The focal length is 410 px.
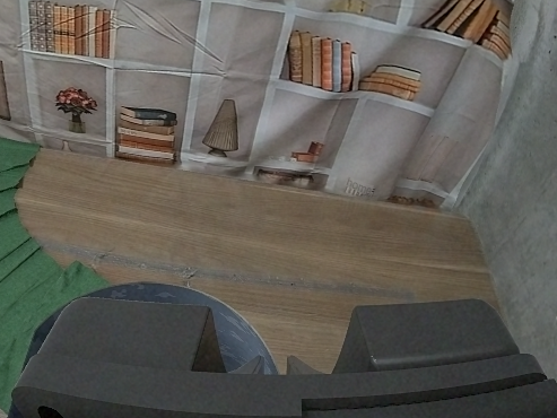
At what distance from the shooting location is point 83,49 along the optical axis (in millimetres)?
679

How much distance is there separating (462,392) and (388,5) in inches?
29.01

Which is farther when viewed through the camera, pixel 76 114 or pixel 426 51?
pixel 76 114

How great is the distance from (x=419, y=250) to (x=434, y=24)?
1.532ft

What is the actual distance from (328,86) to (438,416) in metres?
0.762

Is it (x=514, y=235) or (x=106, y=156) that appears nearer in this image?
(x=514, y=235)

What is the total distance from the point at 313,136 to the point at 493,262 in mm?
503

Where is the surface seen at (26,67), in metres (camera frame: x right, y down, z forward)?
(-0.523, -0.289, 0.692)

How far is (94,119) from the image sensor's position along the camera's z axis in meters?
0.795

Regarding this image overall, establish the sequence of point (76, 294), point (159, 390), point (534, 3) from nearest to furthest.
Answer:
point (159, 390)
point (76, 294)
point (534, 3)

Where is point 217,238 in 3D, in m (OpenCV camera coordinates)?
(-0.116, 0.058, 0.766)

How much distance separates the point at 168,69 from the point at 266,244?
0.388 meters

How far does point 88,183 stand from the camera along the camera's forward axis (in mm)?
795

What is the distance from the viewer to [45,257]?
64.9 cm

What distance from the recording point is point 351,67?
2.358 feet

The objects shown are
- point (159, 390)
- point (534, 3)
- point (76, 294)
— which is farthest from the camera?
point (534, 3)

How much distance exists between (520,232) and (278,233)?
513 millimetres

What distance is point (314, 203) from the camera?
0.883 meters

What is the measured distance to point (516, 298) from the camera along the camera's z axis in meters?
0.730

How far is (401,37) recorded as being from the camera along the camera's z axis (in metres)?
0.679

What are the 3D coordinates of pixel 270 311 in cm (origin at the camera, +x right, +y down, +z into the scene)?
(-1.3, 17.5, 68.0)

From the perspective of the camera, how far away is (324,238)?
0.818 m
